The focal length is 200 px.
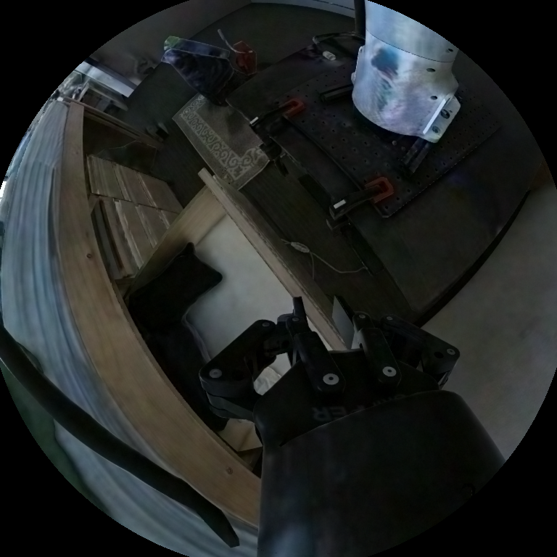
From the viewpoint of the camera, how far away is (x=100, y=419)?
0.492ft

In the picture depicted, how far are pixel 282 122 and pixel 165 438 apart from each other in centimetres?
58.4

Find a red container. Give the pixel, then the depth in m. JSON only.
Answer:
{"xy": [247, 54], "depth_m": 0.742}

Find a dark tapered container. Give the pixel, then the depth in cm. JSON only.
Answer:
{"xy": [197, 65], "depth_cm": 71.7}

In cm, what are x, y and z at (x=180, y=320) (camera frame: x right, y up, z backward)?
(-27.3, -11.7, -51.1)

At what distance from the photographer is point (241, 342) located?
9.9 cm

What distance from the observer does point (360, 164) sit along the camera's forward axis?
0.850 feet

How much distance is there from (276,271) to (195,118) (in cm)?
161.8

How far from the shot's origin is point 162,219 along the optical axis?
2.691ft

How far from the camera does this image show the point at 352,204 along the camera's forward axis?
0.240 metres

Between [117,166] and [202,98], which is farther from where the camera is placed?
[202,98]

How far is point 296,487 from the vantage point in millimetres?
26

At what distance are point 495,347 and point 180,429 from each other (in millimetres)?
848

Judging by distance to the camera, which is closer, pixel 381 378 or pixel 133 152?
pixel 381 378

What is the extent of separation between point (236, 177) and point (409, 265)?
3.582 feet

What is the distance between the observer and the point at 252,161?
40.96 inches

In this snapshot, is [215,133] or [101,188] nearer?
[101,188]

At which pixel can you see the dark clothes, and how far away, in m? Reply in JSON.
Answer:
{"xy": [199, 279], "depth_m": 0.483}

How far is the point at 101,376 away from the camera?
0.647 feet

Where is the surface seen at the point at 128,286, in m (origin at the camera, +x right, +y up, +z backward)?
(-0.446, -0.023, -0.481)
